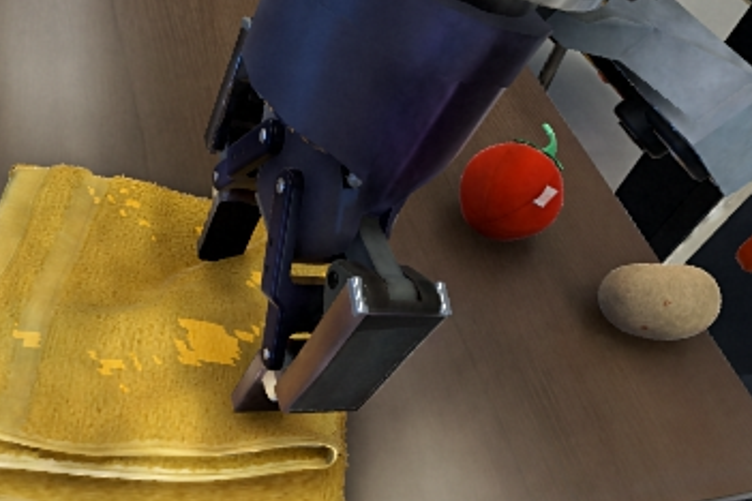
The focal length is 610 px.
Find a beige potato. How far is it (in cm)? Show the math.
Pixel: (675, 285)
Edge pixels: (659, 263), (659, 339)
Size in the image = 339 - 263 = 76 px
True size ≈ 3.8 cm
Distance from the camera = focal length * true size / size in the image = 610 * 3.8 / 76 = 30.5 cm
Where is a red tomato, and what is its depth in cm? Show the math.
Pixel: (504, 189)
Edge pixels: (496, 145), (533, 235)
Size in the image = sqrt((533 - 496)^2 + (235 - 145)^2) = 97 px
True size ≈ 5.1 cm
Distance from the camera = focal length * true size / size in the image = 610 * 5.1 / 97 = 32.1 cm
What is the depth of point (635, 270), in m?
0.305
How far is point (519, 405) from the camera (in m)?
0.292
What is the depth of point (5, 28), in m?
0.402
